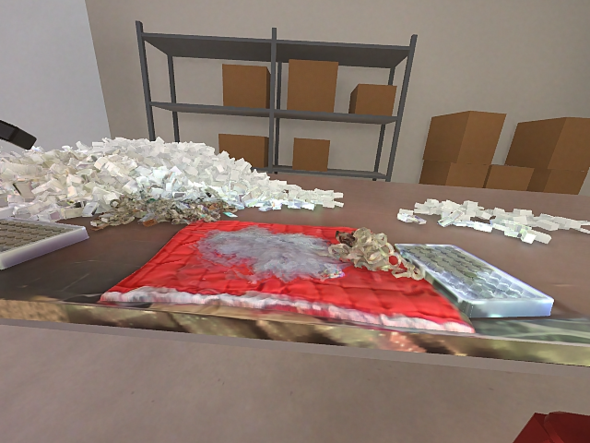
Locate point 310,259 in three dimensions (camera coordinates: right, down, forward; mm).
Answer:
(18, 45, 273)

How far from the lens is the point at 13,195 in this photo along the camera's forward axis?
36.8cm

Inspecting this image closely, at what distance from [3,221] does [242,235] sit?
32.3cm

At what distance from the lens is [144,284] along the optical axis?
21.6cm

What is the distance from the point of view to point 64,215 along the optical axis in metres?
0.38

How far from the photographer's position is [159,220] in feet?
1.28

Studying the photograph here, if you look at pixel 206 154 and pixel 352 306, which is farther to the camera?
pixel 206 154

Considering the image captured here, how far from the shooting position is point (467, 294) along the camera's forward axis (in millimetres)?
225

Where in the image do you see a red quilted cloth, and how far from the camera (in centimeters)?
(153, 284), 21.6 centimeters

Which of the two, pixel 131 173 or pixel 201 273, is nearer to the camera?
pixel 201 273

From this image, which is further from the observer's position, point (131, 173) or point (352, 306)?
point (131, 173)

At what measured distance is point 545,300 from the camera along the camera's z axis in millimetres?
215

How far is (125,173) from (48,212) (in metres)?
0.15

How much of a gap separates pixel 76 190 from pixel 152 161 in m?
0.17

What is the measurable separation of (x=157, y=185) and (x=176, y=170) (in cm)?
5.3

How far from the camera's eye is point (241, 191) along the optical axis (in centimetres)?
54.4

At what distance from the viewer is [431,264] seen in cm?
27.8

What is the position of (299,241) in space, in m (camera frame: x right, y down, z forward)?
(0.006, 0.027, 0.320)
